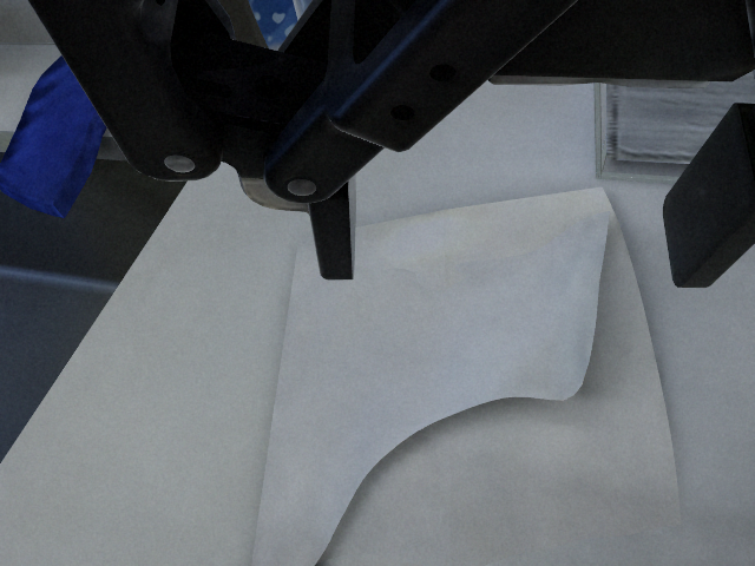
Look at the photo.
Tell me how to nudge the arm so it's aiming right at point <563, 256>. Answer: 46 mm right, then 59 mm up
Do we move right or left to line up with the paper towel at pixel <510, 337>? Answer: Right
How far must the jaws travel forward to reach the level of the paper towel at pixel <510, 337>? Answer: 113 mm
Relative to the gripper, is point <152, 520> on the left? Answer: Yes
